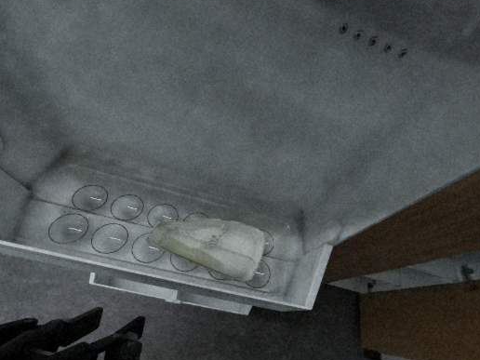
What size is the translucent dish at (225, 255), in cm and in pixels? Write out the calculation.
Actual size: about 14.6 cm
Opposite edges: (161, 221), (260, 260)
Size in the image = sqrt((260 - 161)^2 + (260 - 221)^2) = 106 px
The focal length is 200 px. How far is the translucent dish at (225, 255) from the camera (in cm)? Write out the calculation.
Depth = focal length * actual size / size in the image = 200 * 14.6 / 106 = 27.5 cm
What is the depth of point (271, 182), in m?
0.315
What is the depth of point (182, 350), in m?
1.203
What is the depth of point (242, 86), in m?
0.198
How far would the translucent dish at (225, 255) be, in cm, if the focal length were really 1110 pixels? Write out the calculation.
Depth = focal length * actual size / size in the image = 1110 * 14.6 / 106 = 152.9 cm
